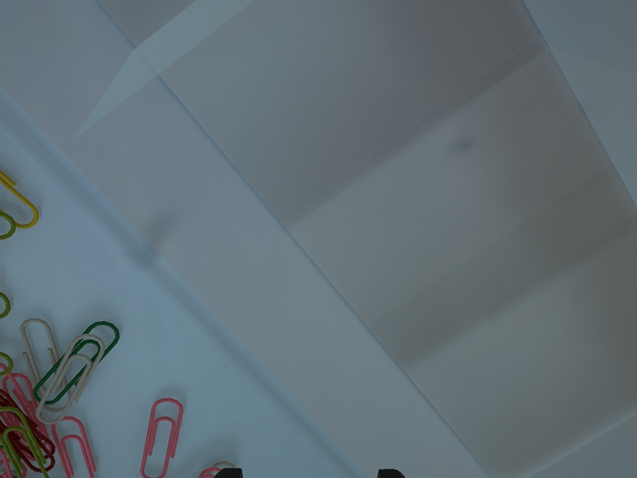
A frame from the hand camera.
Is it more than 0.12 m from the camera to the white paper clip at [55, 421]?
yes

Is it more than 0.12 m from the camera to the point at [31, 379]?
yes

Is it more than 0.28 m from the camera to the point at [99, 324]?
no

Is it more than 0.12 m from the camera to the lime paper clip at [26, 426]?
yes

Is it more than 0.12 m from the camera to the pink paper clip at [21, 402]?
yes

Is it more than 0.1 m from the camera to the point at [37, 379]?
yes

